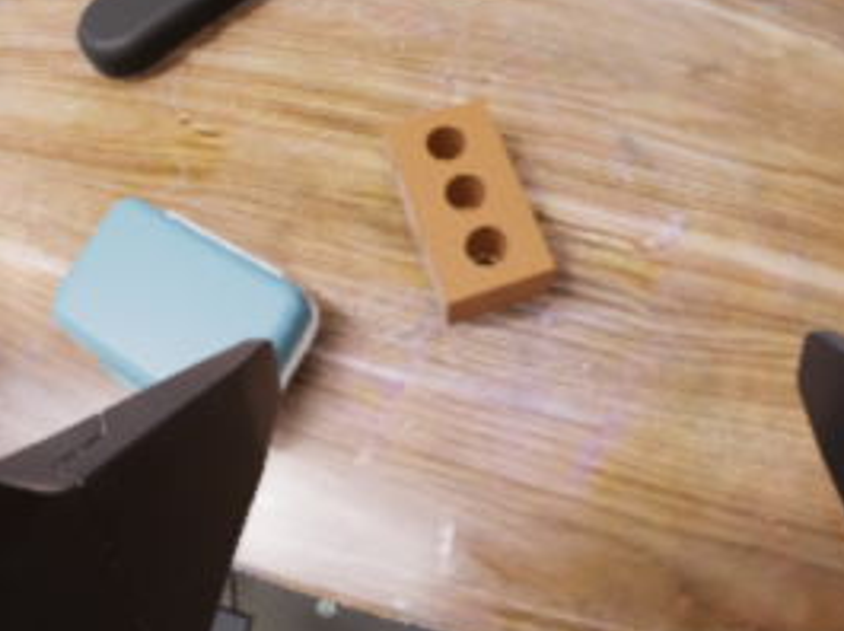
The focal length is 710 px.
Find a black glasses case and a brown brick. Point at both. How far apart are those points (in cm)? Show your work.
Black glasses case: pixel (109, 39), depth ≈ 34.4 cm
Brown brick: pixel (428, 167), depth ≈ 32.8 cm
Difference in the image plane ≈ 21.2 cm
Depth difference = 34.4 − 32.8 = 1.6 cm
Distance = √(difference in the image plane² + depth difference²) = √(21.2² + 1.6²) = 21.3 cm
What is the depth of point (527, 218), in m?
0.323
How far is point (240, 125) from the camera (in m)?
0.368
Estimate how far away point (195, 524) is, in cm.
8.0
